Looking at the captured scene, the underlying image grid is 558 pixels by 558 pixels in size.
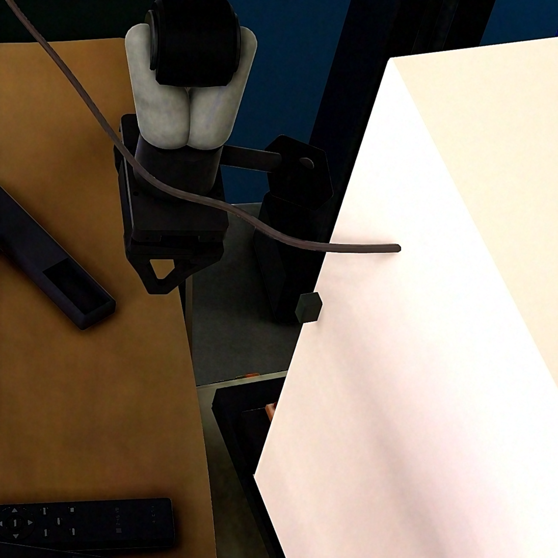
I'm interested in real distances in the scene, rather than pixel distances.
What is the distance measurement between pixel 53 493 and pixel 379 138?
0.567m

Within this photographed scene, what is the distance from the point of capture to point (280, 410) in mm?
1301

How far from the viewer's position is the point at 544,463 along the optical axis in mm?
986

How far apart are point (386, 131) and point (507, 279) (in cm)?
13.0

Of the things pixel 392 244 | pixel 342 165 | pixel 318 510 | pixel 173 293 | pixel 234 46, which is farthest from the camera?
pixel 342 165

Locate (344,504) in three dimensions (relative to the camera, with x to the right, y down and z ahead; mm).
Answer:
(37, 127, 1226)

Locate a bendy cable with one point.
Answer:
(88, 103)

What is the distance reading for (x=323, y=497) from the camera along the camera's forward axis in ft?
4.120

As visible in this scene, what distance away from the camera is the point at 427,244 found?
1.069 m

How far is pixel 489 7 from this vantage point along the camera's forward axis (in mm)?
2055

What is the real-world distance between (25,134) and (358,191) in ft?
2.299

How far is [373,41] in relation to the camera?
2.110 metres

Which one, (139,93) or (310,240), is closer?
(139,93)

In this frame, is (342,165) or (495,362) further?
(342,165)

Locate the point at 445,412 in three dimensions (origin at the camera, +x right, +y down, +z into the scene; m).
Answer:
(0.083, 0.066, 1.079)

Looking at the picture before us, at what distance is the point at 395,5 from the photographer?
80.63 inches

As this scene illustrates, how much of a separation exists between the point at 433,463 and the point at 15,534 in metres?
0.511

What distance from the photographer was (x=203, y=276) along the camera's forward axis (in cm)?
241.3

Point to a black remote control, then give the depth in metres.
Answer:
(21,232), 1.704 metres
